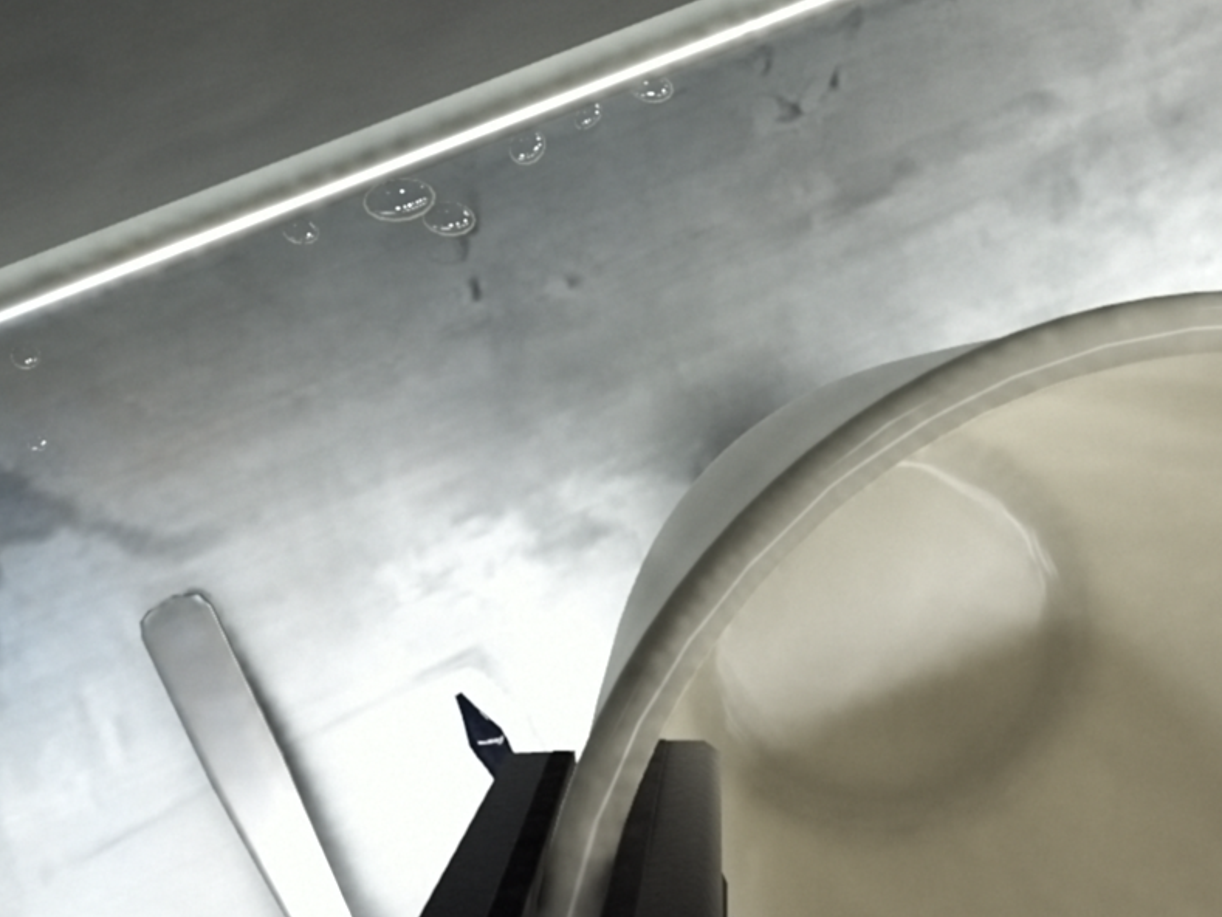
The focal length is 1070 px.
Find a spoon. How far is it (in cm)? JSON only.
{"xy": [191, 676], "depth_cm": 17.0}
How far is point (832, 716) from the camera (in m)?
0.15
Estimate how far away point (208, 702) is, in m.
0.17
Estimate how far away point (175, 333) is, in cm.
16.7
